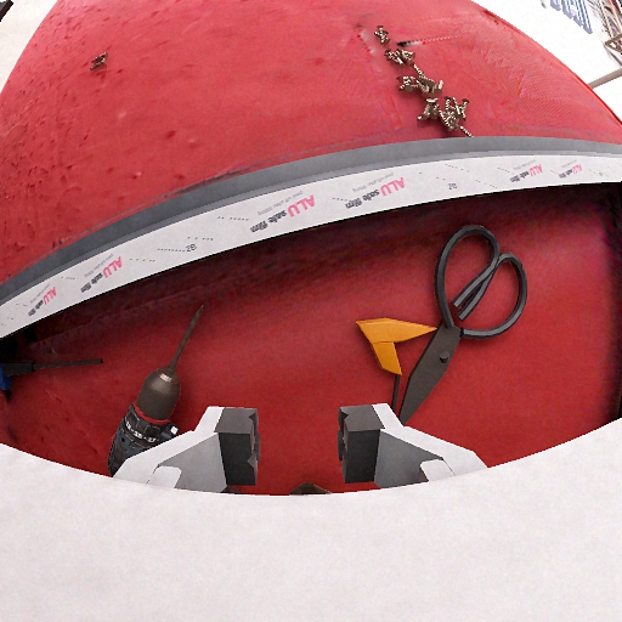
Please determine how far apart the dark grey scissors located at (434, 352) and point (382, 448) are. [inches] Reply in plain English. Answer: The dark grey scissors located at (434, 352) and point (382, 448) sit about 8.8 inches from each other.
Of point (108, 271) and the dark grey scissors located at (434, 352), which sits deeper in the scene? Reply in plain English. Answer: Comparing the dark grey scissors located at (434, 352) and point (108, 271), the more distant object is the dark grey scissors located at (434, 352).
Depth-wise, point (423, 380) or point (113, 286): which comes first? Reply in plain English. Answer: Checking point (423, 380) against point (113, 286), the one with less depth is point (113, 286).
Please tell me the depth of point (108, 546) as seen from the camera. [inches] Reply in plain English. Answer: Seen from the camera, point (108, 546) lies at a depth of 0.9 inches.
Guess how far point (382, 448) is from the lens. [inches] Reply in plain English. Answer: By my estimate, point (382, 448) is 2.8 inches from the camera.
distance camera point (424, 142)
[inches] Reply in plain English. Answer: The photo places point (424, 142) at a depth of 7.7 inches.
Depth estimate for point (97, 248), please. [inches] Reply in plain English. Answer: The distance from the camera to point (97, 248) comes out to 7.5 inches.
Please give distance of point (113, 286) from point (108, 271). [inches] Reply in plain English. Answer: The straight-line distance between point (113, 286) and point (108, 271) is 0.5 inches.
